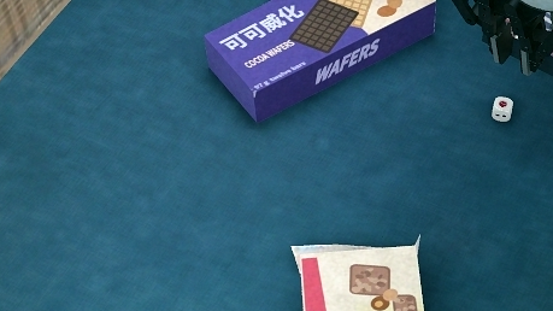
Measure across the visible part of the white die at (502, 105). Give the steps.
Actual size ≈ 2.3 cm
Endpoints: (500, 121), (504, 97)
Size in pixels = √((504 − 500)² + (121 − 97)²) = 24 px
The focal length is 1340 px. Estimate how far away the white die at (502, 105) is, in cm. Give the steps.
Distance from the camera = focal length × actual size / size in pixels = 1340 × 2.3 / 24 = 128.4 cm
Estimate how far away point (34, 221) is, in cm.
128.1
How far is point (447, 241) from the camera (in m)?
1.232
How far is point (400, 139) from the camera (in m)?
1.308
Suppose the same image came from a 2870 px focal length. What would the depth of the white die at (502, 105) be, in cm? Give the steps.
Distance from the camera = focal length × actual size / size in pixels = 2870 × 2.3 / 24 = 275.0 cm
